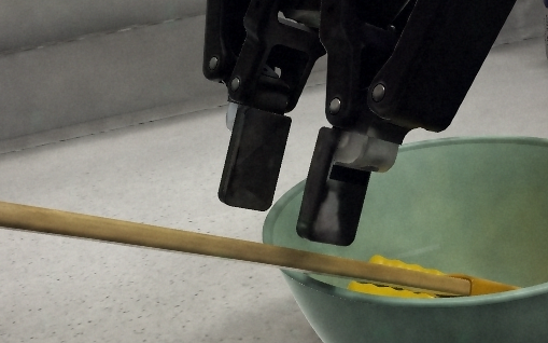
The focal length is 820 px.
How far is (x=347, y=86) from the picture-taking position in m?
0.254

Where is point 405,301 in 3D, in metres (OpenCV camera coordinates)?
(0.046, 0.045, 0.285)

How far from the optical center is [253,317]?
465 mm

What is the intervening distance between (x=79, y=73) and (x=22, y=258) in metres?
0.313

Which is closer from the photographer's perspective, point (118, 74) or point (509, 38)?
point (118, 74)

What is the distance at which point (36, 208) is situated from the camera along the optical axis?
22.7 centimetres

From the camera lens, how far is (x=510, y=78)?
2.652 feet

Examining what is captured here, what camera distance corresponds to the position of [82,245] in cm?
60.3

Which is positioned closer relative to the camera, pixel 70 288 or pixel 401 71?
pixel 401 71

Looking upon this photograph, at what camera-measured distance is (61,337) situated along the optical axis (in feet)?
1.580

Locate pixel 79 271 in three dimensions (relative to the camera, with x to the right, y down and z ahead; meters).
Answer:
(-0.134, 0.069, 0.562)

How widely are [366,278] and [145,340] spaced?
196 millimetres

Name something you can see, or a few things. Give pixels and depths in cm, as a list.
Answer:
- wooden-handled utensil (185, 239): 25.7 cm

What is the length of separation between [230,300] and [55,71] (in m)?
0.460

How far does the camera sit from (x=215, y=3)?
0.319 meters

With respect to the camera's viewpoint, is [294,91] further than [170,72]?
No

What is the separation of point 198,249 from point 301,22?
91 millimetres

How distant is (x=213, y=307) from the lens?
48.3cm
